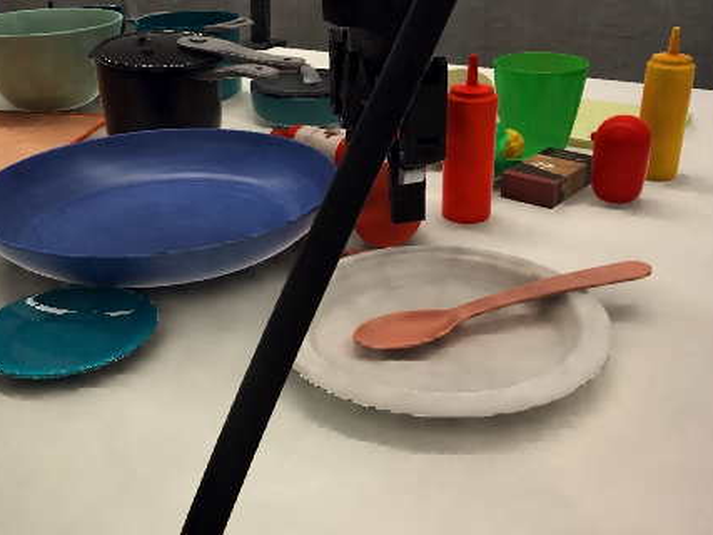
(1) What's the camera's distance to the blue plate seen at (177, 211)? A rough figure will do.
Solution: 0.62 meters
(2) What's the camera's distance to the red squeeze bottle seen at (465, 152)? A rough figure will do.
Solution: 0.58 meters
(3) What's the camera's distance to the pink utensil seen at (408, 333)? A rough figure will do.
Solution: 0.45 meters
(4) What's the camera's distance to the black cookware seen at (179, 57)? A rough figure will do.
Solution: 0.71 meters
(5) What's the camera's distance to the small teal plate seen at (106, 331)? A rough figure will do.
Solution: 0.47 meters
(6) What's the camera's distance to point (473, 460)? A rough figure will do.
Solution: 0.37 meters
(7) How far does the camera sit from the yellow squeeze bottle seen at (677, 86)? A rough figure will do.
Solution: 0.64 meters
(8) Tell me the distance from the viewpoint to point (92, 0). A rough figure will do.
Solution: 1.61 meters
